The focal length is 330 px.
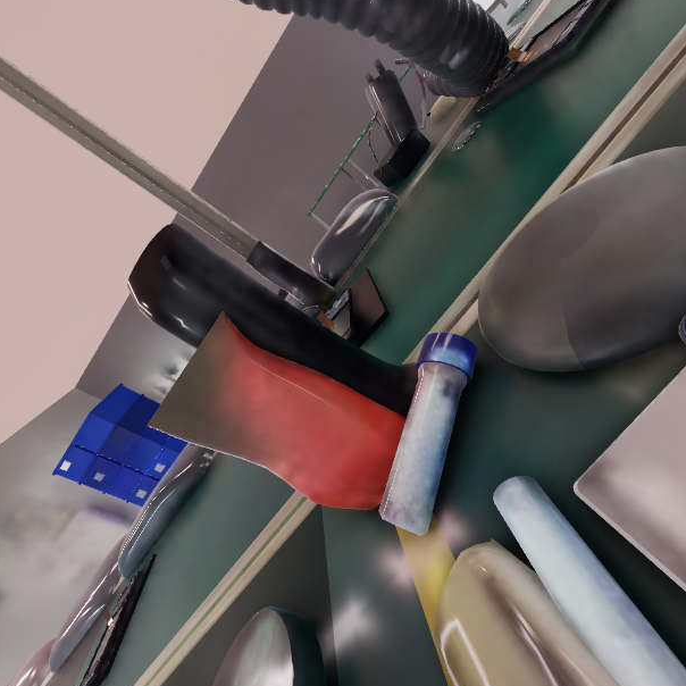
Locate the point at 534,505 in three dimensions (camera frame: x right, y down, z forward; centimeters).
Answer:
(7.0, 6.0, 12.1)

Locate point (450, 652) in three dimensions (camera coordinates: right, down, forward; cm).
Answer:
(4.2, 12.3, 13.1)

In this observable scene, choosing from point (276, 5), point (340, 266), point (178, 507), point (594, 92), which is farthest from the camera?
point (178, 507)

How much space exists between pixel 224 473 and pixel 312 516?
38.7 cm

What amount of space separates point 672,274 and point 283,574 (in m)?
0.304

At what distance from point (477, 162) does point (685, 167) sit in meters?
0.311

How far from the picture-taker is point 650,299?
0.126 meters

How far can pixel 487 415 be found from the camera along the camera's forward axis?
18.3cm

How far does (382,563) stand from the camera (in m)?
0.187

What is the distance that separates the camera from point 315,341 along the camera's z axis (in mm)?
218

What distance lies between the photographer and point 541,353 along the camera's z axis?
0.520 feet

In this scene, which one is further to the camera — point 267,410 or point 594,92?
point 594,92

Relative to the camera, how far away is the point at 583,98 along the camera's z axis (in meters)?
0.287

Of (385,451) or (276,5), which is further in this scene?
(276,5)

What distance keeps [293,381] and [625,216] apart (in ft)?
0.598

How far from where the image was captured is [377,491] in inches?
8.31

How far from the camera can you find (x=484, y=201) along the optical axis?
33.5cm
